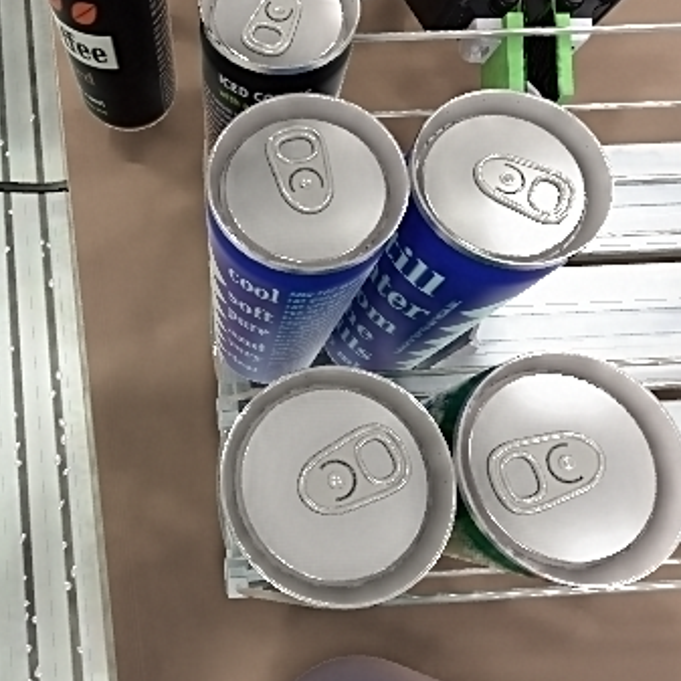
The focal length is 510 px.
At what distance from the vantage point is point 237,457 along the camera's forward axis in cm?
11.4

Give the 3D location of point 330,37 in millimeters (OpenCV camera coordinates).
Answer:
(-6, -98, 174)

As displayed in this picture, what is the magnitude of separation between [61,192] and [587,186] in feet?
1.331

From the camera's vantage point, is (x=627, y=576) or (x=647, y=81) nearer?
(x=627, y=576)

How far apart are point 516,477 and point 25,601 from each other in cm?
35.4

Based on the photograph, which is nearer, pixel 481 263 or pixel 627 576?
pixel 627 576

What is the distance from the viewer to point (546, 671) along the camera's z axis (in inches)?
9.90

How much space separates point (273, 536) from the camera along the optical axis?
109mm

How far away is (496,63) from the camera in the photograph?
259 millimetres

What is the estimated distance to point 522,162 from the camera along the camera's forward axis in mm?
150

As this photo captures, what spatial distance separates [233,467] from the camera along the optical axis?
0.113 m

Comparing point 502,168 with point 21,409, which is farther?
point 21,409

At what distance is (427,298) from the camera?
163 mm

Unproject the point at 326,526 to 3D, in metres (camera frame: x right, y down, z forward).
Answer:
(-0.004, 0.041, 0.112)

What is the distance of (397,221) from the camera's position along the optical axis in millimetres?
135

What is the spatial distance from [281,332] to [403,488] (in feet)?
0.231

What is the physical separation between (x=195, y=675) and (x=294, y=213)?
0.685ft
